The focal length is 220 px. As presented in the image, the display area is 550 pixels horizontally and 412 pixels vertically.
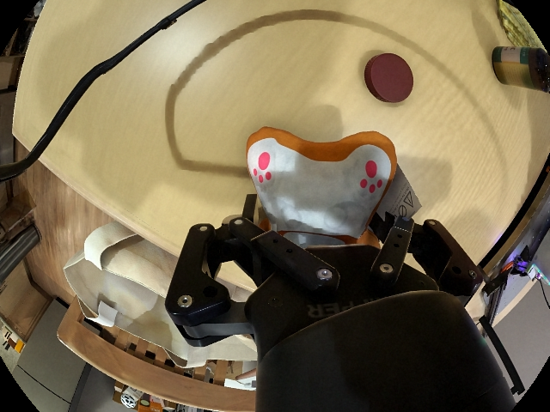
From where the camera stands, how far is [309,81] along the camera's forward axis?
13.9 cm

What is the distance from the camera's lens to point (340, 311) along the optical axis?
6.6cm

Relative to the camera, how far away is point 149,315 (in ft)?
1.052

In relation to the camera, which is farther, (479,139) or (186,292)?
(479,139)

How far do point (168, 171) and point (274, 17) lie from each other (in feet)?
0.493

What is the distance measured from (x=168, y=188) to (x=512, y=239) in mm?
593

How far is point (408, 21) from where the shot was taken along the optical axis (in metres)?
0.108

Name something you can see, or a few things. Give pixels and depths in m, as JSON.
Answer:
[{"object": "dark maroon bottle cap", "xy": [383, 77], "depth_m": 0.125}]

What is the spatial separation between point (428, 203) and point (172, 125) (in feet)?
0.840

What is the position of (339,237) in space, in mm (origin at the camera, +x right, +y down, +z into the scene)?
(39, 19, 126)

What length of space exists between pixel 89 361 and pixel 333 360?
18.23 inches

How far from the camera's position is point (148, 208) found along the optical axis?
18.4 cm

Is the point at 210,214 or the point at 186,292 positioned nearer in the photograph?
the point at 186,292

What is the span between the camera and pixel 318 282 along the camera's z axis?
0.232ft

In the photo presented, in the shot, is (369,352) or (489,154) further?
(489,154)

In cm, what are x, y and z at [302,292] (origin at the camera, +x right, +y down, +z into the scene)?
(1.0, 3.2, 7.4)

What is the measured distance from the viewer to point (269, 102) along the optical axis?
14.6cm

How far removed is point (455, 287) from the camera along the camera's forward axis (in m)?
0.070
